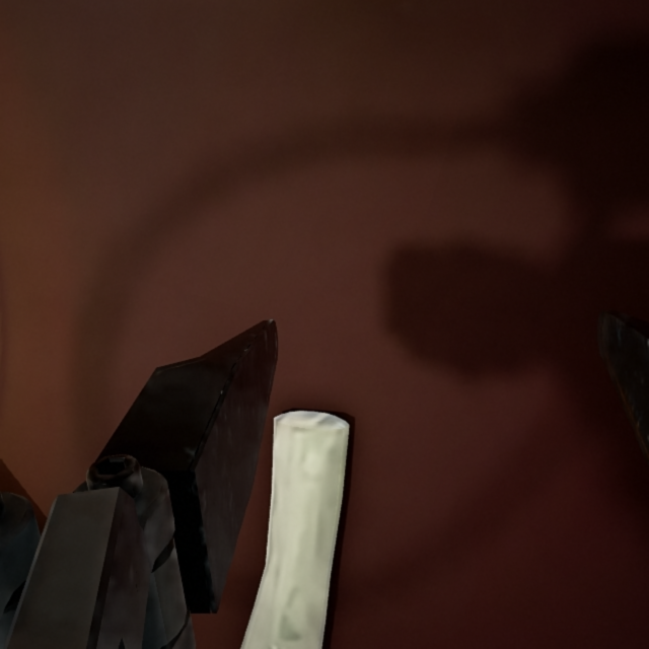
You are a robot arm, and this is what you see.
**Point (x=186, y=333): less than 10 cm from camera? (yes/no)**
no

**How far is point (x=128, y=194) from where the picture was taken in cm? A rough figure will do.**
23 cm

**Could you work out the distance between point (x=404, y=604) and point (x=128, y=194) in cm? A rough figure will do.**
18 cm

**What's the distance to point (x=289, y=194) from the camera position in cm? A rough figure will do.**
22 cm

